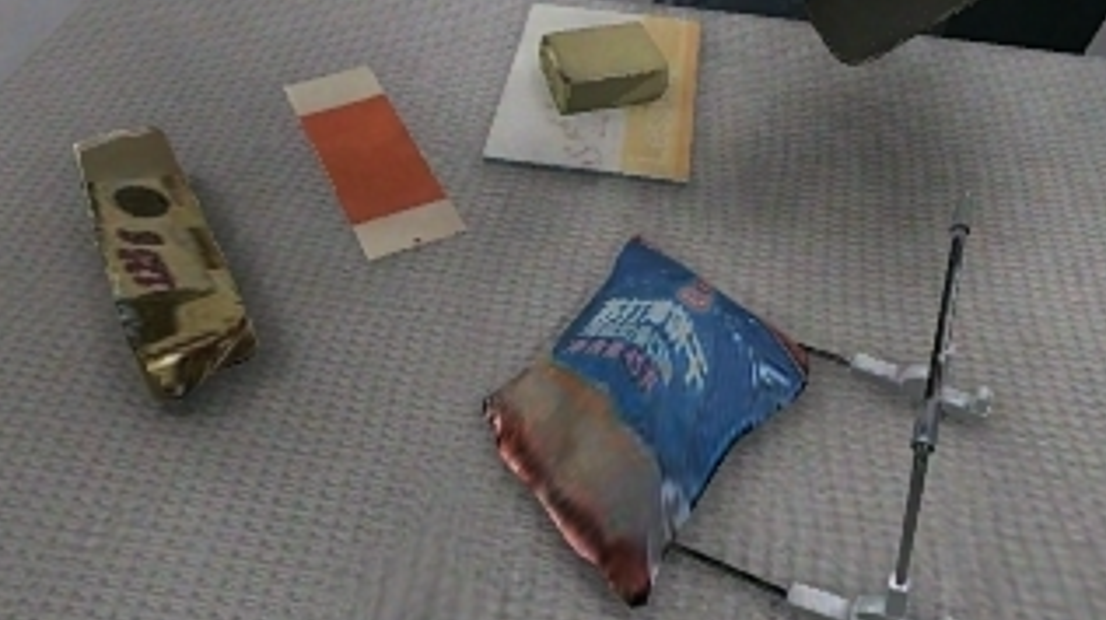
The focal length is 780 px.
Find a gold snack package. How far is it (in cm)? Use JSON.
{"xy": [180, 260], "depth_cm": 44.0}
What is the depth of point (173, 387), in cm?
40.4
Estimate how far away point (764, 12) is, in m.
0.84
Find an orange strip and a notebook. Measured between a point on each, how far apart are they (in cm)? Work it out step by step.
Orange strip: pixel (344, 131), depth ≈ 57.9 cm
Notebook: pixel (558, 141), depth ≈ 56.6 cm
Difference in the image plane ≈ 15.9 cm
Depth difference = 57.9 - 56.6 = 1.3 cm
Distance = sqrt(difference in the image plane^2 + depth difference^2) = sqrt(15.9^2 + 1.3^2) = 16.0 cm
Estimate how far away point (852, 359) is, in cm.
45.3
